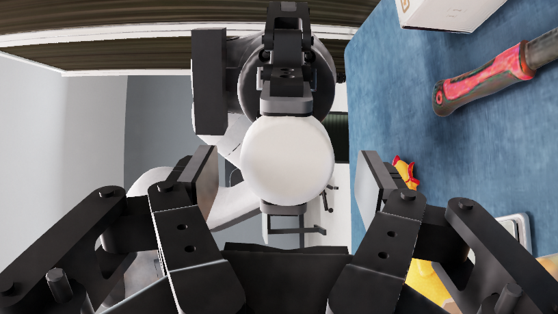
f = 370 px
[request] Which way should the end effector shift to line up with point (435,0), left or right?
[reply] right
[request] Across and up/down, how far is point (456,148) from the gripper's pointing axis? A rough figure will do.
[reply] right 19 cm, down 7 cm
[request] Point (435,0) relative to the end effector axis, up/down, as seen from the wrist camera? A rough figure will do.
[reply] up 8 cm
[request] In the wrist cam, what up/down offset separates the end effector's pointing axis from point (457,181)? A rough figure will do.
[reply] down 11 cm
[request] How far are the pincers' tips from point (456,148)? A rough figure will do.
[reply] 29 cm
